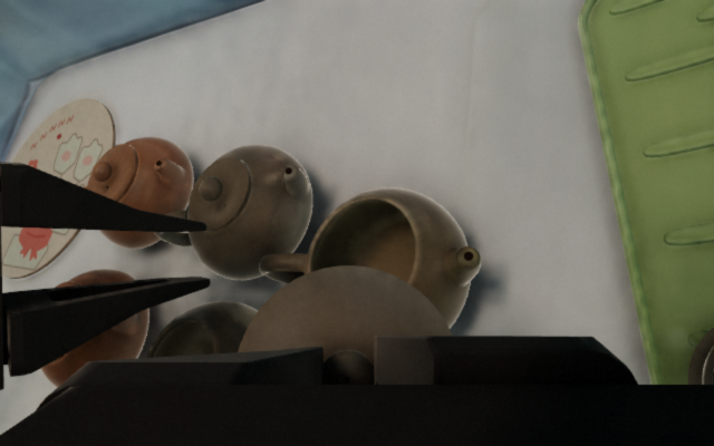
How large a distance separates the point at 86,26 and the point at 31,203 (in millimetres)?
387

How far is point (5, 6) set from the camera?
461 mm

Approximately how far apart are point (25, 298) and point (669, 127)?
0.267 meters

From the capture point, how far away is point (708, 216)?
8.15 inches

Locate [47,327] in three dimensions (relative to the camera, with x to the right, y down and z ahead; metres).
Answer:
(-0.099, 0.033, 0.170)

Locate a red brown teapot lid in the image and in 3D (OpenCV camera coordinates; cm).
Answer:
[104,183], at (-16.8, -2.6, 35.3)

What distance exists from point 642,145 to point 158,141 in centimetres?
29.5

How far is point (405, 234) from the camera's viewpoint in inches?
10.70

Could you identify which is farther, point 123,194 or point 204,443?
point 123,194

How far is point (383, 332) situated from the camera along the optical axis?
13.5 centimetres

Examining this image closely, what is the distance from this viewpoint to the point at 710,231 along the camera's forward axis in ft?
0.667

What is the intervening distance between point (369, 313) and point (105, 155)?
29.9 centimetres

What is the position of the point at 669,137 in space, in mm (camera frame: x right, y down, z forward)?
(133, -36, 225)

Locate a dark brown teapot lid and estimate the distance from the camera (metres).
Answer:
[211,192], 0.283 metres

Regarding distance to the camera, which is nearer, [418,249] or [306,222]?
[418,249]

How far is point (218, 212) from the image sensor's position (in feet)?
0.940

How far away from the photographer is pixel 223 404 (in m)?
0.048

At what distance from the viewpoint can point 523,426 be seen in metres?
0.046

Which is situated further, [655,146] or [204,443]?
[655,146]
